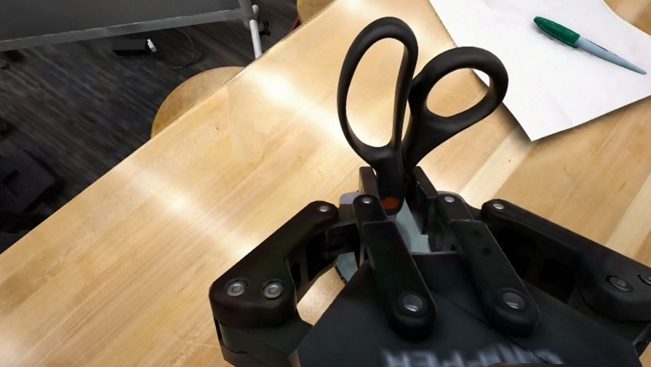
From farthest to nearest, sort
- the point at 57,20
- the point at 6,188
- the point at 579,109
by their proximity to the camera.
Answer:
1. the point at 6,188
2. the point at 57,20
3. the point at 579,109

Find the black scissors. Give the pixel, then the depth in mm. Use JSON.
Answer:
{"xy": [432, 128], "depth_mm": 134}

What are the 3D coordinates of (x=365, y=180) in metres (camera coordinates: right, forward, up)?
(0.020, 0.147, 0.002)

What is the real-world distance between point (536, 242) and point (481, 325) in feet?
0.17

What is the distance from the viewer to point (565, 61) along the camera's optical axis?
1.050ft

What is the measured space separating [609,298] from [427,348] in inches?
2.18

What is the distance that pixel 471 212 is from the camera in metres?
0.12

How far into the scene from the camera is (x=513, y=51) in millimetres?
327

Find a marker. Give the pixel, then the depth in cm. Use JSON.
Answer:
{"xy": [590, 47], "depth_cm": 31.6}

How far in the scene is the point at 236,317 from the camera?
3.14 inches

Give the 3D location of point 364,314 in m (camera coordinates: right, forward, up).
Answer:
(0.010, 0.077, -0.034)

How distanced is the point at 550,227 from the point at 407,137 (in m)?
0.07

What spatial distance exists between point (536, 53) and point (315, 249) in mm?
366

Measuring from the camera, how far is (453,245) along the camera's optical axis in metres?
0.10

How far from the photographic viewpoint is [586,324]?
2.83 inches

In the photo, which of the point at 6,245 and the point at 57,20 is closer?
the point at 6,245

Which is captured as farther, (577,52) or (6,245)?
(6,245)

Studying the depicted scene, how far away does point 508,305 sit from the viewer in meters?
0.07

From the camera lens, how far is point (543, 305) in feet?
0.25
